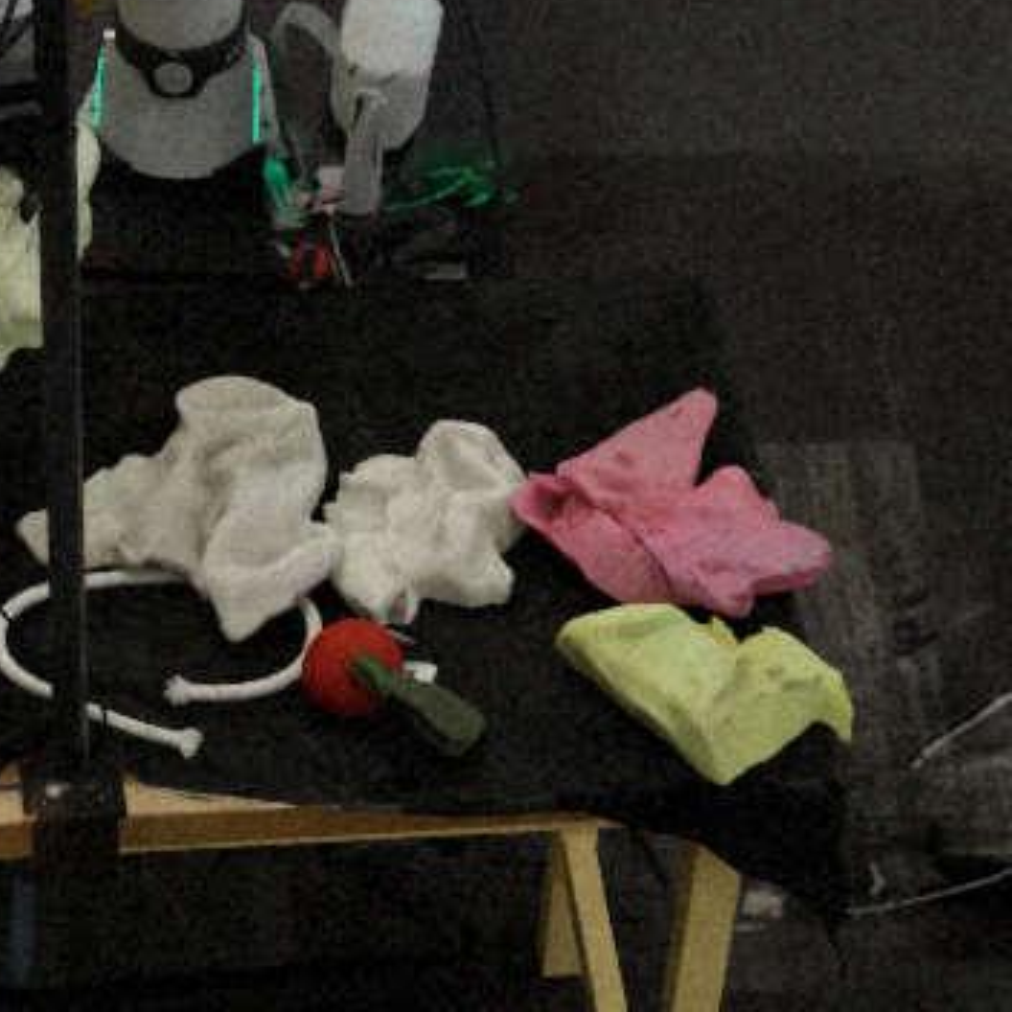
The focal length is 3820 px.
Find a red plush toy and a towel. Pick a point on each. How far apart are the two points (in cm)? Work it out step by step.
Red plush toy: at (363, 654), depth ≈ 295.5 cm
Towel: at (234, 550), depth ≈ 302.6 cm
Difference in the image plane ≈ 12.8 cm
Depth difference = 302.6 - 295.5 = 7.1 cm
Distance = √(difference in the image plane² + depth difference²) = √(12.8² + 7.1²) = 14.6 cm
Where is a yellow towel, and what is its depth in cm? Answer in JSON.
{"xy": [780, 679], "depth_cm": 297.7}
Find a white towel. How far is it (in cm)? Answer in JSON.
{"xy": [455, 484], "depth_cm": 311.4}
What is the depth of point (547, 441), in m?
3.229
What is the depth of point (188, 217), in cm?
353.1
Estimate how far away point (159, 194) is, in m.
3.554
